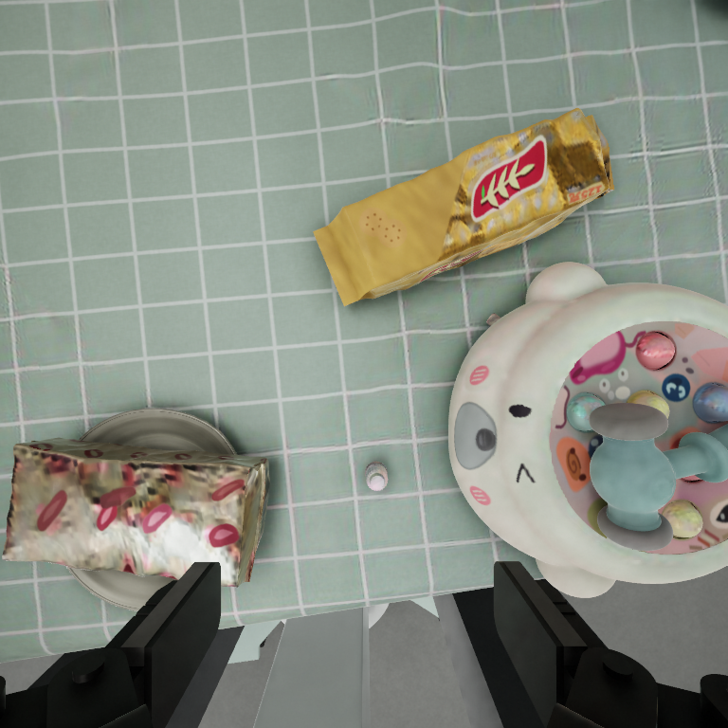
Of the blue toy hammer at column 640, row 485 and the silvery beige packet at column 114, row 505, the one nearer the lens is the blue toy hammer.
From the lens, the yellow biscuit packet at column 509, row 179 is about 22.8 cm away.
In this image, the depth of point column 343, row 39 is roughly 26.9 cm.
